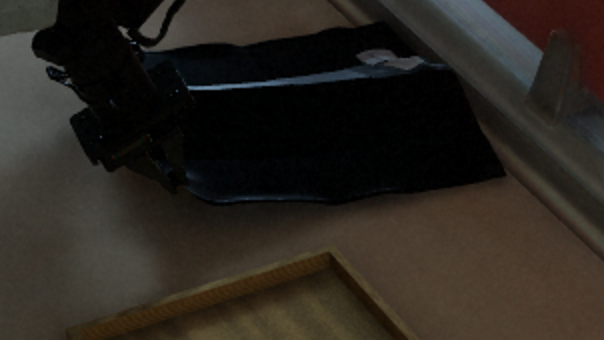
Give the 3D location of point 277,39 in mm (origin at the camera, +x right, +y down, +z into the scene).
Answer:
(-25, -130, 2400)

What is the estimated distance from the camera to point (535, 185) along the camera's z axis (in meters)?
2.23

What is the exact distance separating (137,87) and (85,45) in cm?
6.7

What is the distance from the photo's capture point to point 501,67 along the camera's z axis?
2.27 meters

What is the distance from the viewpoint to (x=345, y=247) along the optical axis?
211.8 centimetres

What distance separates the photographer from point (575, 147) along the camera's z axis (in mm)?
2174

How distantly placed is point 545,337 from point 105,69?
1.399ft

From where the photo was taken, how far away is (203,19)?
8.042 ft

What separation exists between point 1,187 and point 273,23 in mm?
378

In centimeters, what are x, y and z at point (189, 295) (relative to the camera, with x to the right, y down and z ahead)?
(-9.5, 10.5, 202.2)

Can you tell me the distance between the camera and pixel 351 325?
201.1cm

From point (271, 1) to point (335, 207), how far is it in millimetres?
377

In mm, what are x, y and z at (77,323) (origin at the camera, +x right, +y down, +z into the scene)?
(-190, 129, 2034)

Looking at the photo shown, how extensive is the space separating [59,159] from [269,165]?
20.2 cm

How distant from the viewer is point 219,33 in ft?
7.96

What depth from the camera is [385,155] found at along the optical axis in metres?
2.22

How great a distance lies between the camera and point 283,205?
217.3 cm
